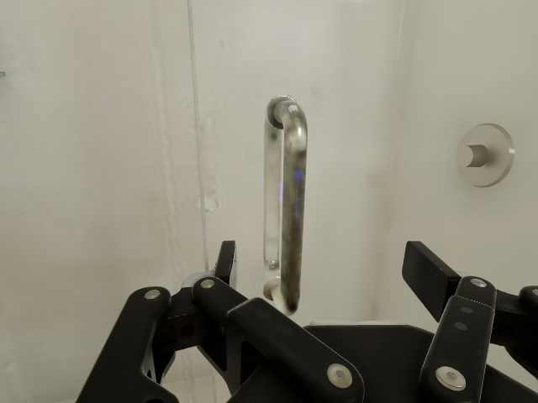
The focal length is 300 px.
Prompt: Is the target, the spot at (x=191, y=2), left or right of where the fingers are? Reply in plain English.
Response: For alignment with the spot at (x=191, y=2), the direction of travel is left.

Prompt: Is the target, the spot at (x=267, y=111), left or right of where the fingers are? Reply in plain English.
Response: For alignment with the spot at (x=267, y=111), the direction of travel is left.

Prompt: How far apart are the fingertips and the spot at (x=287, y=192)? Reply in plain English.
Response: Measured from the fingertips, the spot at (x=287, y=192) is 10.9 centimetres away.

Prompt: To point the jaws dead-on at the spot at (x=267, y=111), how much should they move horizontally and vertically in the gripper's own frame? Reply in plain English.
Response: In the gripper's frame, pointing the fingers straight at the spot at (x=267, y=111) calls for a shift of 2.6 centimetres to the left and 7.0 centimetres up.

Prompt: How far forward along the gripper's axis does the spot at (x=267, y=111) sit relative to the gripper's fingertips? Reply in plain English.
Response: The spot at (x=267, y=111) lies ahead of the gripper tips, along the gripper axis, by 15.5 centimetres.

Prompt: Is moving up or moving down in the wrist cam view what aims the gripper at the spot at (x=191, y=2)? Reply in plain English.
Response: In this camera frame, the fingers aim at the spot at (x=191, y=2) once they move up.

